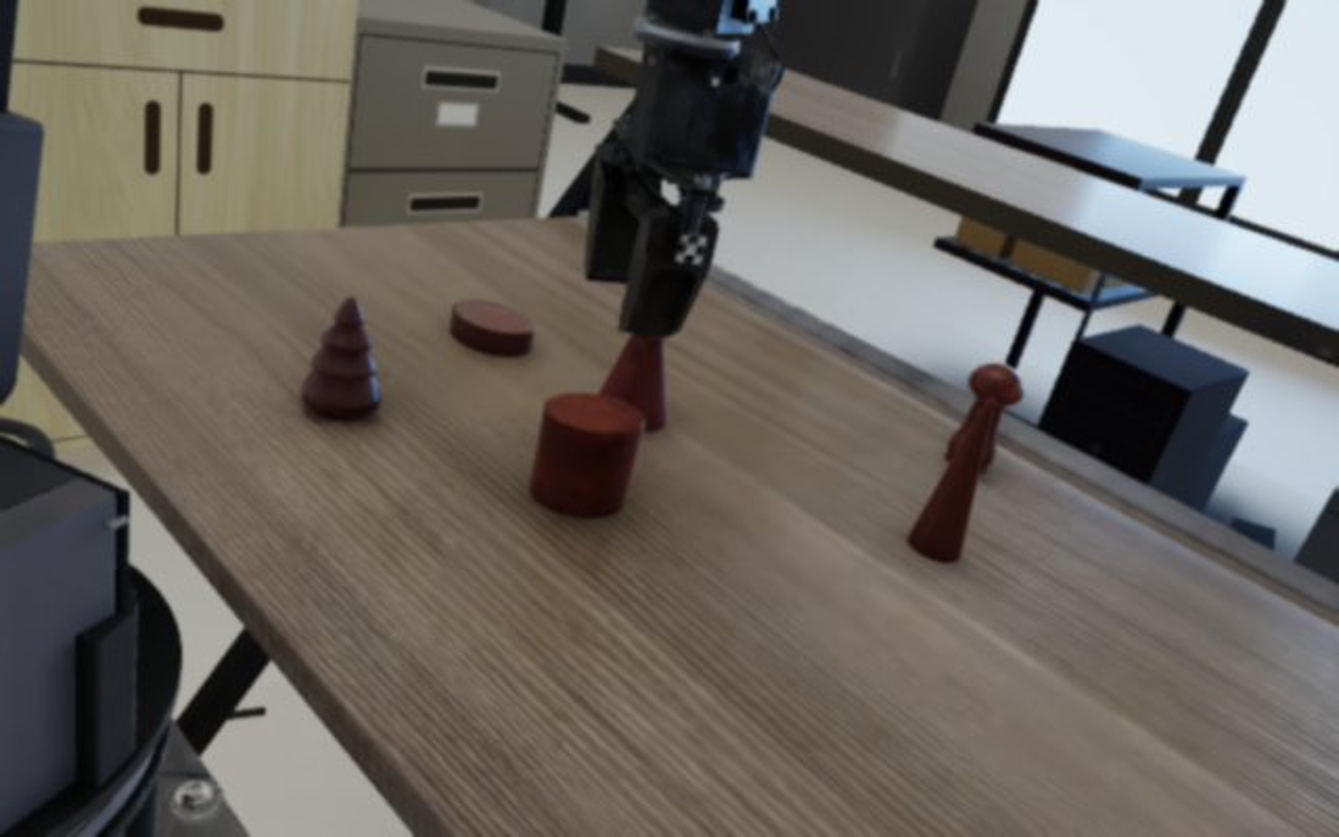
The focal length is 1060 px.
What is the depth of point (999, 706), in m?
0.383
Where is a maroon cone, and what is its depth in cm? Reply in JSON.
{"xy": [946, 503], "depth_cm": 45.9}
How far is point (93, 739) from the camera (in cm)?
15.4
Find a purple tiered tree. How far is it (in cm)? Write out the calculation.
Location: (342, 394)
Endpoints: (342, 303), (342, 420)
Apparent size = 420 - 303 = 117 px
True size ~ 5.0 cm
Depth = focal length * true size / apparent size = 1060 * 5.0 / 117 = 45.3 cm
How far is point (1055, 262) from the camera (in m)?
1.897
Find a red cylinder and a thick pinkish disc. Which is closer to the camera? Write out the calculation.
Red cylinder: pixel (609, 434), depth ~ 41.7 cm
Thick pinkish disc: pixel (515, 333), depth ~ 55.2 cm
Comparison: 41.7 < 55.2
Closer to the camera: red cylinder
